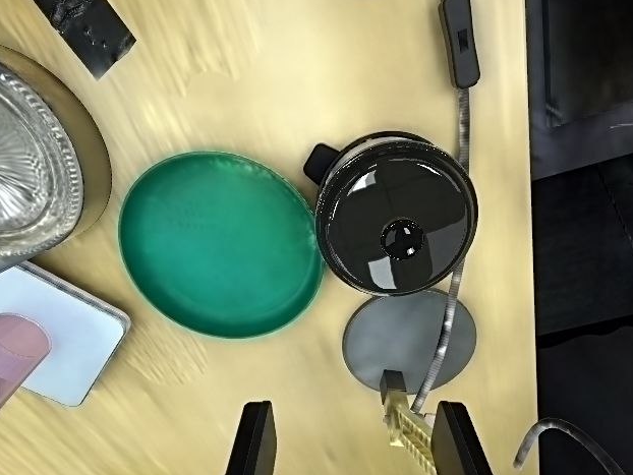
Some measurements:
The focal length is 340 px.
Q: The pink translucent cup @ column 11, row 355 on the left side of the tool?
A: yes
Q: Left/right offset of the black lamp cord switch @ column 457, row 19 with respect to the end effector? Answer in cm. No need to be exact. Digits only. Use signs: + is right.
A: 8
Q: how far in front of the tool tip is the black lamp cord switch @ column 457, row 19, along the approach
Answer in cm. No need to be exact. Digits only.
A: 22
Q: The green plate @ column 257, row 234 within 40 cm of the fingers' ends?
A: yes
Q: How far off is the spot at column 78, row 0 from the fingertips in each gripper direction? Answer in cm. No need to be exact. Digits only. Positive means right and down and forward.
A: -19, -14, 24
Q: Could you tell me how far to the left or right the spot at column 141, row 10 is from the fingers? Answer in cm. No need to be exact. Digits only. Positive means right.
A: -15
